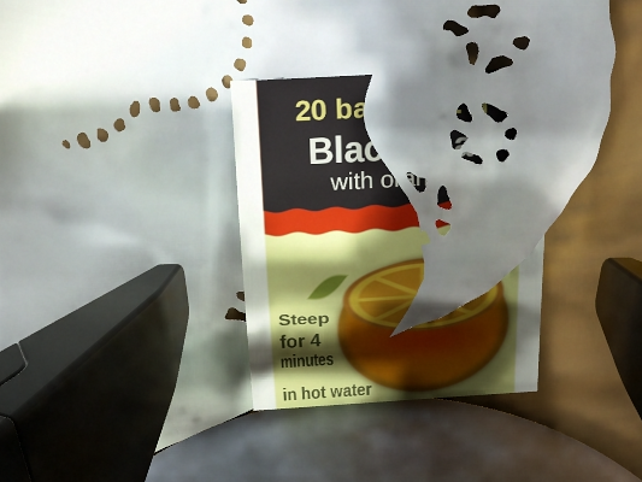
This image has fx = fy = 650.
What depth does the camera see the tea bag packet near (295, 198) at, in mm?
Answer: 117
What is the direct line distance between the surface at (182, 174) and the tea bag packet near (295, 198), in mm?
Answer: 21
Camera-to-surface at (248, 310) range, in mm?
Answer: 121
So how far is the surface at (118, 240) from the surface at (4, 77), in mm?
Answer: 35
The surface at (477, 244) — depth, in mm?
Answer: 116
